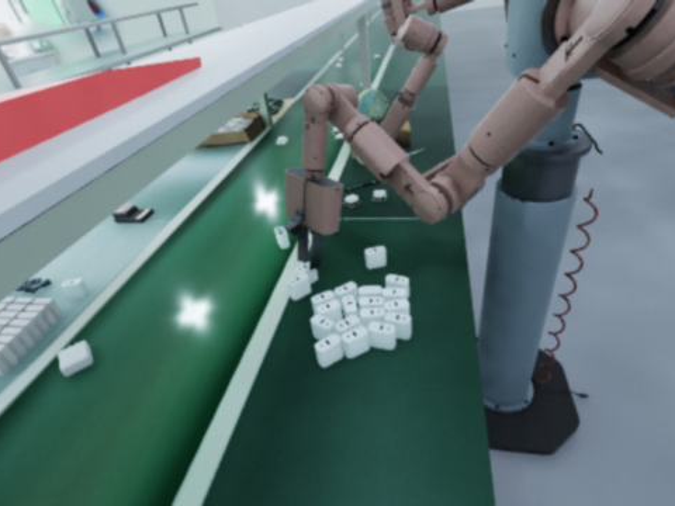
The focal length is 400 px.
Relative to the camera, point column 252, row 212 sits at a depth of 1.194 metres.
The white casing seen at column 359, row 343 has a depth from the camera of 0.690 metres.
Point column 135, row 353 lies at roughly 0.774 metres from the camera.
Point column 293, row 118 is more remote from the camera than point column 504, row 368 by 0.717 metres.
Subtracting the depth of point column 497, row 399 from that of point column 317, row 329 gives -0.591 metres.
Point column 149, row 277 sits 0.982 metres from the camera.
